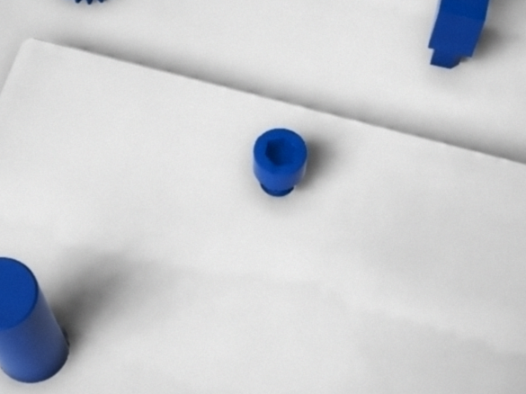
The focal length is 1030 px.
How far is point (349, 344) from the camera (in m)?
0.245
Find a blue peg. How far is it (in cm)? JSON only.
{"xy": [22, 319], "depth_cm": 20.6}
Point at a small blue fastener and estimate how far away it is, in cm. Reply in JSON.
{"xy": [275, 174], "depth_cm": 24.3}
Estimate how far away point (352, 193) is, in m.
0.258
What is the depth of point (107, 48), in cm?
28.6
